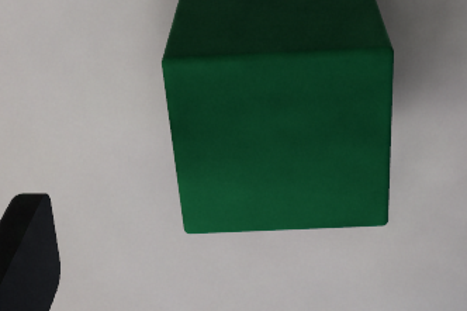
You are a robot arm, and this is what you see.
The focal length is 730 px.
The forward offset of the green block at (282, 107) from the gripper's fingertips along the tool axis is 13 millimeters.
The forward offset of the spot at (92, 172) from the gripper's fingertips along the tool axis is 65 millimeters.
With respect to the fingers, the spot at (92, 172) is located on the left.
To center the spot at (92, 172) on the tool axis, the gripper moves 57 millimeters left and 38 millimeters down.
